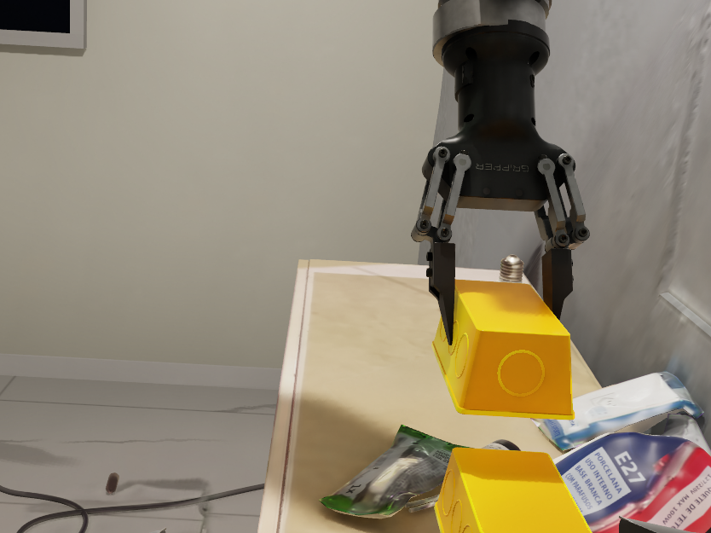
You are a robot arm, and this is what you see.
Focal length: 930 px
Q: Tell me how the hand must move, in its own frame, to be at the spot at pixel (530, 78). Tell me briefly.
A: About 109 mm right, 159 mm up and 367 mm forward.
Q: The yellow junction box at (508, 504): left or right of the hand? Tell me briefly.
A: I'm going with right.
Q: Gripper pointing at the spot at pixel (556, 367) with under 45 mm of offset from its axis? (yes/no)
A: No.
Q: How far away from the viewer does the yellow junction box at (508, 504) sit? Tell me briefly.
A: The yellow junction box at (508, 504) sits about 478 mm away.
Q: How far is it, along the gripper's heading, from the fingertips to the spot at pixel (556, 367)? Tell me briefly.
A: That'd be 286 mm.
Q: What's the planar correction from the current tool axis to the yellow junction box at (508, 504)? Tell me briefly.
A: Move 74 mm right and 75 mm down.
